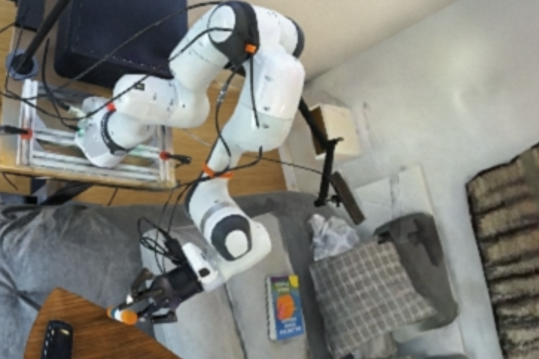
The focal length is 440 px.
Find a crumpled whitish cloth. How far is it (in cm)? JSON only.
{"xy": [340, 236], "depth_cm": 217.7}
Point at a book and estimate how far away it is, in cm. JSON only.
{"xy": [292, 322], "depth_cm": 155.2}
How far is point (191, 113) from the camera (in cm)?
103.2
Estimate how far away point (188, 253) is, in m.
0.842
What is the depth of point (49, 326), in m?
0.774
